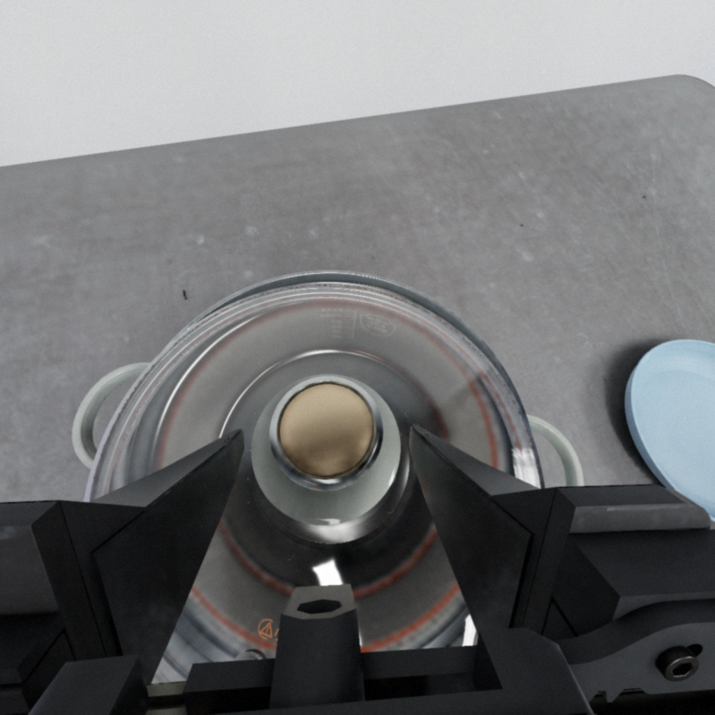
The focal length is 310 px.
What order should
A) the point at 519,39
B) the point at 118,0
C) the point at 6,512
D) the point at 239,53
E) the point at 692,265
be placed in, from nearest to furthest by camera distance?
the point at 6,512 → the point at 118,0 → the point at 239,53 → the point at 692,265 → the point at 519,39

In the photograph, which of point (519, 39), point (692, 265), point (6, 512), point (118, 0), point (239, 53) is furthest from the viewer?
point (519, 39)

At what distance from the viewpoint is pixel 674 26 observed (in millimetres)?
557

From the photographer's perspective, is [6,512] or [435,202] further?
[435,202]

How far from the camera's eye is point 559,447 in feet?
0.662

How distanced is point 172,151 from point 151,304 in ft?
0.860

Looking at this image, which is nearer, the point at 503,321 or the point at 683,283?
the point at 503,321

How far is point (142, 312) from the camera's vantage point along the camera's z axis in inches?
13.80

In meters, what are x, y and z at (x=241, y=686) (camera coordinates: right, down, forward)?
(-0.015, 0.042, 0.040)

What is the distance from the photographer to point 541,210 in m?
0.456

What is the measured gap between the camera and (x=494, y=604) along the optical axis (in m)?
0.076

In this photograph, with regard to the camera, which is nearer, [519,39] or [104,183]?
[104,183]

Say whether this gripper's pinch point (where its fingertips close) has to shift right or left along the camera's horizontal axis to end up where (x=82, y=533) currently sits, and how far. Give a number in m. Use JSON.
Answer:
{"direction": "left", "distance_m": 0.037}

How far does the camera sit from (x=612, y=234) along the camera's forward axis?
44.6 centimetres

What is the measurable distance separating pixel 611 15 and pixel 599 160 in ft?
0.768

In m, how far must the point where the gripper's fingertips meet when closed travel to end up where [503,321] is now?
0.318

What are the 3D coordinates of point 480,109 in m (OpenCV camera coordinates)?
(0.214, -0.433, 0.547)

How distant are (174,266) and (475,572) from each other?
42.3 cm

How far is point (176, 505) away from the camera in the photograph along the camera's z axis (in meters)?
0.081

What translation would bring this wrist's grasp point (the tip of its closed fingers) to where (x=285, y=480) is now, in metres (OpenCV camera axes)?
(-0.019, 0.019, 0.005)

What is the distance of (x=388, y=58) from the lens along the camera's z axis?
1.510ft

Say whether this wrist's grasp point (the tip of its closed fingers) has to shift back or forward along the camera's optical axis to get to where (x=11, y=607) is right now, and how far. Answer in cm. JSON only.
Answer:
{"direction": "back", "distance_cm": 8.1}

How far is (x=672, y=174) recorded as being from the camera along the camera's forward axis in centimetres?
50.9

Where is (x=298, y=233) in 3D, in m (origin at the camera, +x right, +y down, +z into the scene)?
(-0.077, -0.163, 0.410)

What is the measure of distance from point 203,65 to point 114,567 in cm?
55.9

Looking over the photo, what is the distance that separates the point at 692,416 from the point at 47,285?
2.396 ft

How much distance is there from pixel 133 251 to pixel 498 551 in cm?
47.0
